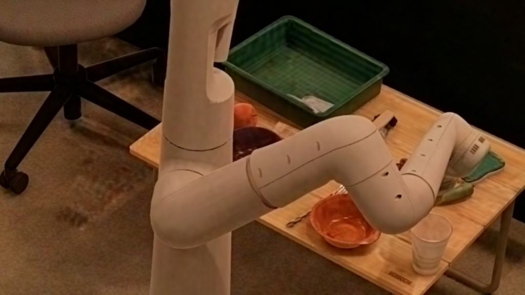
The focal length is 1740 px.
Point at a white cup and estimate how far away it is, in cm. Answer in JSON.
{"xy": [426, 248], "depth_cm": 368.4}
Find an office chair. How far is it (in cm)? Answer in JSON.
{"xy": [103, 20], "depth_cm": 431.0}
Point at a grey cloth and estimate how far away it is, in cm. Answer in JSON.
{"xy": [319, 108], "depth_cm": 417.9}
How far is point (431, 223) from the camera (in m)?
3.744
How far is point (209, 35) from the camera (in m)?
3.183
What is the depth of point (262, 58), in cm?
433.3
